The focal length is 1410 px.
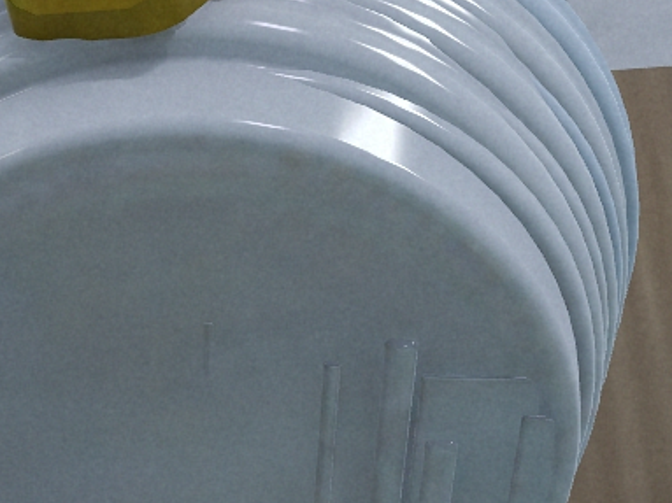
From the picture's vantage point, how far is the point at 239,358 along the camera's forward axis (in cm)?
12.4

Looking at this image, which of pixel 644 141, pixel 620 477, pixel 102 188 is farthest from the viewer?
pixel 644 141

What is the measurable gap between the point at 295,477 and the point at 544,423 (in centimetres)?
2.4

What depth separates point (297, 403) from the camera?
127 mm

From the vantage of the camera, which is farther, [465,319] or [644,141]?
[644,141]

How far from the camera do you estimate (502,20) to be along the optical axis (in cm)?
13.6

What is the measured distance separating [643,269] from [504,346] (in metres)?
0.427

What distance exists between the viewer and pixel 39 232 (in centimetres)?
11.7

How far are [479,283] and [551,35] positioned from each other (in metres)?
0.035

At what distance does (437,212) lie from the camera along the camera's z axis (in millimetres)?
116

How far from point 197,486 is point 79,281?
2.5cm

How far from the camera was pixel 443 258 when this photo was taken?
0.393 ft

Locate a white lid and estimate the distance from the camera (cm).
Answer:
(597, 70), 14.8 cm

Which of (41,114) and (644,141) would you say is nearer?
(41,114)

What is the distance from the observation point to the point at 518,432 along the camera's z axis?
5.10 inches

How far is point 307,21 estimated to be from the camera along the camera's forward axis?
4.76 inches

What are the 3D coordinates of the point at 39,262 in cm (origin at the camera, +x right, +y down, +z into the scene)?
(-2.5, 0.1, 11.8)

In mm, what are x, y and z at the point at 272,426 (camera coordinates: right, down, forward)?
(-6, 16, 129)
